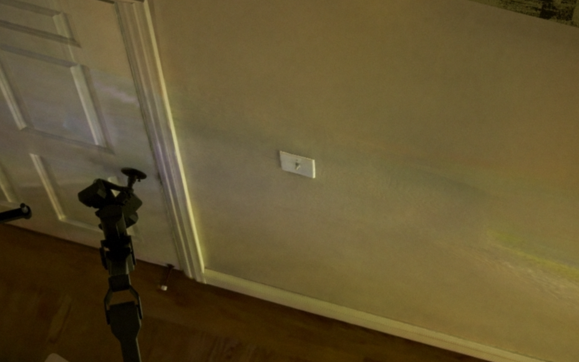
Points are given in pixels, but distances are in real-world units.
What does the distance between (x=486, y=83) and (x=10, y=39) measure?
1.106 m

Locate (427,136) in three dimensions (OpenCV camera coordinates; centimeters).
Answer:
(28.7, -9.3, 403.9)

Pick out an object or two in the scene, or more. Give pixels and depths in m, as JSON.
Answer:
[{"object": "light switch plate", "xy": [307, 163], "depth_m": 4.412}]

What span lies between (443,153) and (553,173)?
0.238 m

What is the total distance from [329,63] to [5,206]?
201.1cm

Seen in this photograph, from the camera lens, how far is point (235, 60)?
12.896 feet

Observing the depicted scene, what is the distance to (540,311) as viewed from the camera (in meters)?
5.048

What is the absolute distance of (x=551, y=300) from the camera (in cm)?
491.9

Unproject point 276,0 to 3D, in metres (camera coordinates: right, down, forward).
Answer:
(-0.024, -0.332, 3.577)

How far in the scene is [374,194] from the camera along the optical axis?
4.502 meters

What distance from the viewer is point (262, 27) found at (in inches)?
146.61

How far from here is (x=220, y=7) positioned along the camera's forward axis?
12.091 feet

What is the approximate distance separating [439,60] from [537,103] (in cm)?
21.7

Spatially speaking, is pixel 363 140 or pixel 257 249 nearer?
pixel 363 140

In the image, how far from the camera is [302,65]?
3852mm

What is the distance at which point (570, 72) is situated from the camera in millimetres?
3513

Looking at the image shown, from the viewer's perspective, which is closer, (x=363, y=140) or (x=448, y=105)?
(x=448, y=105)

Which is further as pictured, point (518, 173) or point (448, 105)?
point (518, 173)
